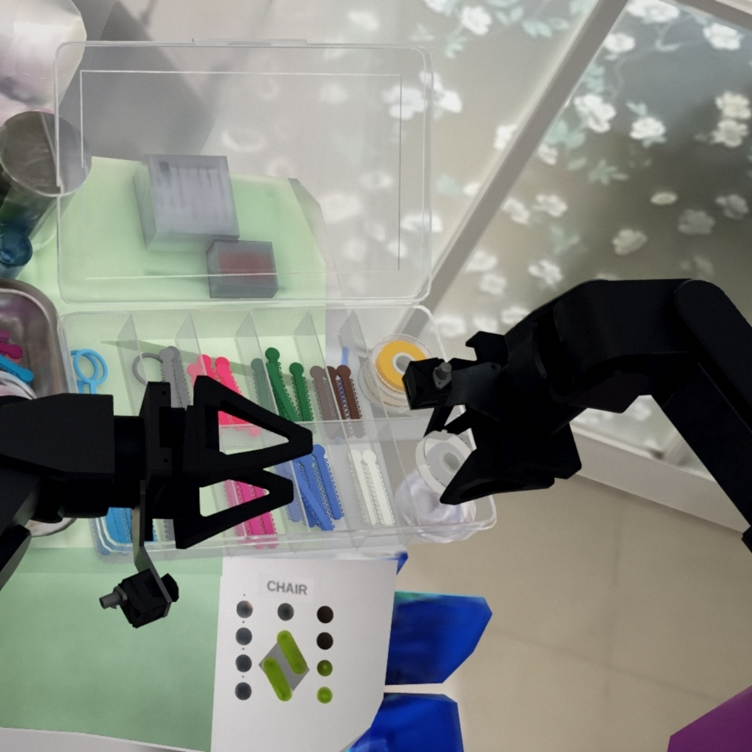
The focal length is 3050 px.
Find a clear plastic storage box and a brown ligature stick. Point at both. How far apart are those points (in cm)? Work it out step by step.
Clear plastic storage box: pixel (274, 175), depth ≈ 216.8 cm
Brown ligature stick: pixel (344, 371), depth ≈ 220.0 cm
Gap in the image plane ≈ 14.8 cm
Depth gap = 220.0 - 216.8 = 3.2 cm
Total distance = √(gap in the image plane² + depth gap²) = √(14.8² + 3.2²) = 15.1 cm
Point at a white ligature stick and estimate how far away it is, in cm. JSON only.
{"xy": [382, 507], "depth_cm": 215.2}
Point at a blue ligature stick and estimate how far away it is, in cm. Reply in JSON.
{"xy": [306, 492], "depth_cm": 213.1}
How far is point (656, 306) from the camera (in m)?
2.005
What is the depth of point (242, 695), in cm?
207.9
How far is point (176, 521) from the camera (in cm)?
191.4
